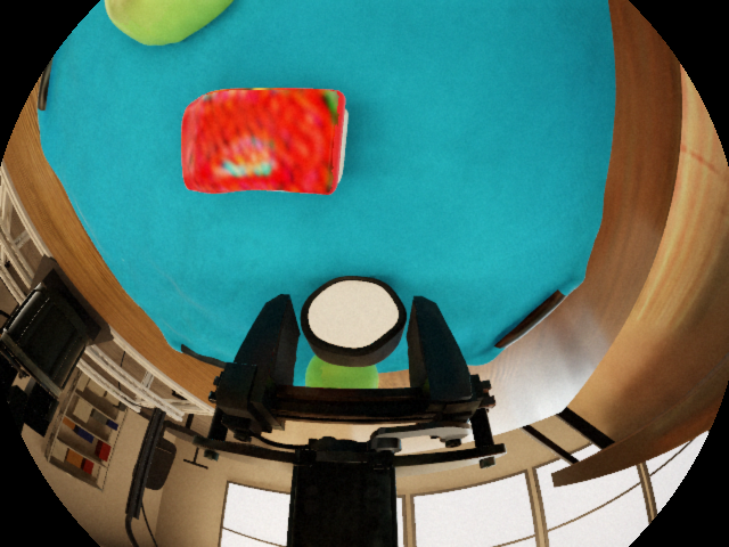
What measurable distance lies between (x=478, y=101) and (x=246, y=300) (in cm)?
13.7

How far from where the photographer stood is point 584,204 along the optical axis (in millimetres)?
92

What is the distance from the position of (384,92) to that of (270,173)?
46 millimetres

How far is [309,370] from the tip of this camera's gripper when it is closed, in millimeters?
45

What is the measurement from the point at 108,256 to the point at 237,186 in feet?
0.440

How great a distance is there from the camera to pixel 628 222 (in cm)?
9.8

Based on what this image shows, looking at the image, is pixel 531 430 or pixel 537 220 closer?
pixel 537 220

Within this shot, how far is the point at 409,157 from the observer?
0.085m

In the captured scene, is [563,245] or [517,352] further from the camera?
[517,352]

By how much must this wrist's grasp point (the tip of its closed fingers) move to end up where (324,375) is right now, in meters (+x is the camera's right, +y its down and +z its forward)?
(-0.015, 0.034, 0.011)

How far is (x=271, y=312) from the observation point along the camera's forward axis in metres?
0.097

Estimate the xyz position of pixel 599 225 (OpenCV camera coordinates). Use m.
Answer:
(0.124, -0.025, 0.097)

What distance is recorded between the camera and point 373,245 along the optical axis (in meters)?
0.109

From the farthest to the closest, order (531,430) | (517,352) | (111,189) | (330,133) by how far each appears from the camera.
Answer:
(531,430) > (517,352) > (111,189) > (330,133)

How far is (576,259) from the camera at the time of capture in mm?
111

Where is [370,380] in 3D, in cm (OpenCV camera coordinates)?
(0.3, 5.6, 13.0)

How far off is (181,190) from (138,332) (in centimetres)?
16.4

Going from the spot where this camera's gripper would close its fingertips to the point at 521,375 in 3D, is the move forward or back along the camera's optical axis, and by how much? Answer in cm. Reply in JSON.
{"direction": "forward", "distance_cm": 8.6}

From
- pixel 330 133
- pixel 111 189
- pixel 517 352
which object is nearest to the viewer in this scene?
pixel 330 133

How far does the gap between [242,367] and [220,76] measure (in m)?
0.100

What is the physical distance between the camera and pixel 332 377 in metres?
0.124

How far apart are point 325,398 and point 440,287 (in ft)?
0.247

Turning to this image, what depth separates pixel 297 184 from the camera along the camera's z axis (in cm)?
6.3

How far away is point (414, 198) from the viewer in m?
0.095

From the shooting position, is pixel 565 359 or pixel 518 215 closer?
pixel 518 215

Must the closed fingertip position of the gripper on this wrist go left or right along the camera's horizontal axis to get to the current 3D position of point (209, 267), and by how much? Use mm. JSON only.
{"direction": "left", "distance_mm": 71}

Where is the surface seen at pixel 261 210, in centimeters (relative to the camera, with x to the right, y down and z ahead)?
(-4.1, -2.5, 9.8)
